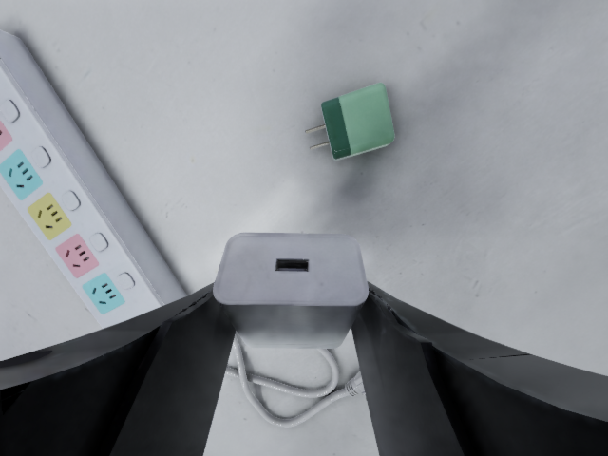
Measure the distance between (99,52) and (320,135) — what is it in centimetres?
20.9

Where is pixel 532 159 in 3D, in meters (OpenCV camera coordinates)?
(0.175, -0.053, 0.170)

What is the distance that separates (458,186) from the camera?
18.1 centimetres

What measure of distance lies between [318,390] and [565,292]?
0.242 m

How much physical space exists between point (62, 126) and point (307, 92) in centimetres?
22.0

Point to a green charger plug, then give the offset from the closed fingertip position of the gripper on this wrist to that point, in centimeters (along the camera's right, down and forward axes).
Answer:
(367,111), offset (4.9, -10.2, 4.6)

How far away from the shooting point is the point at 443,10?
15.8cm

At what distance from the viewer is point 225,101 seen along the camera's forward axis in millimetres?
190

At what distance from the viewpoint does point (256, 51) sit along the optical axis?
0.588 ft

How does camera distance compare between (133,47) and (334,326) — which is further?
(133,47)

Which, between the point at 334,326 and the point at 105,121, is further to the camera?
the point at 105,121

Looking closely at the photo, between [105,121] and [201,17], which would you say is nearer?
[201,17]

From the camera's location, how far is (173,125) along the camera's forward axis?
20.1 cm

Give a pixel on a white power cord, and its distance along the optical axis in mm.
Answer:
[357,386], 214 mm

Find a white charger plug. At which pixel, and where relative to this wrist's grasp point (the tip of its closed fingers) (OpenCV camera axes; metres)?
[284, 283], offset (-0.002, -0.002, -0.029)

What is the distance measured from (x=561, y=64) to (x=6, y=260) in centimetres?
56.1

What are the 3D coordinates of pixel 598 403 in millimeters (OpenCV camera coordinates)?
(31, 18, 23)

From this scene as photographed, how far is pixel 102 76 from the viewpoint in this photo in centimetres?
20.0

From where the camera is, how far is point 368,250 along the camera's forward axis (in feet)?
0.660

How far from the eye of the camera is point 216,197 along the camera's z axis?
0.209 metres
